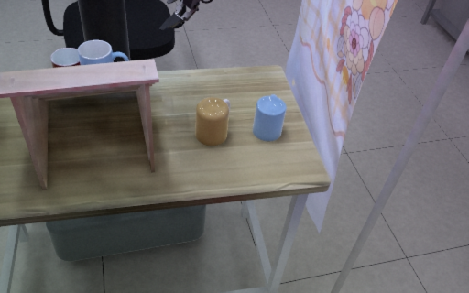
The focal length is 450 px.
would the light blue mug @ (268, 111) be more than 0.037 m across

Yes.

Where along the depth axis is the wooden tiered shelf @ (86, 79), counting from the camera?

Roughly 0.880 m.

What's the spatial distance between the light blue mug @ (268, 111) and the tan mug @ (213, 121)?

Roughly 0.145 m.

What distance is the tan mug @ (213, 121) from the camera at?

Roughly 1.117 m.

